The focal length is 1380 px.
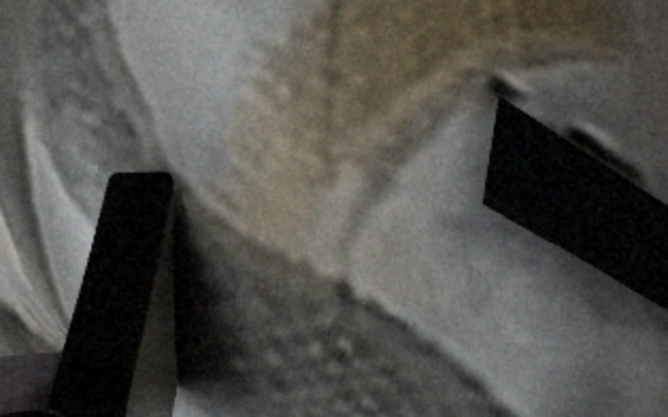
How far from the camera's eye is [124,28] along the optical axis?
0.521ft

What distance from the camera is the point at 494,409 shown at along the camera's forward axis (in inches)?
4.72

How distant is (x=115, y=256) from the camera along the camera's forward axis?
0.140m

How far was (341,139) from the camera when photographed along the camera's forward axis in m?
0.135

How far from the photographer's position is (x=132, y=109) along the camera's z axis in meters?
0.156

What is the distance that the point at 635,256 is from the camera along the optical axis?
116mm

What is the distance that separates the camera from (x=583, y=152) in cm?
12.1
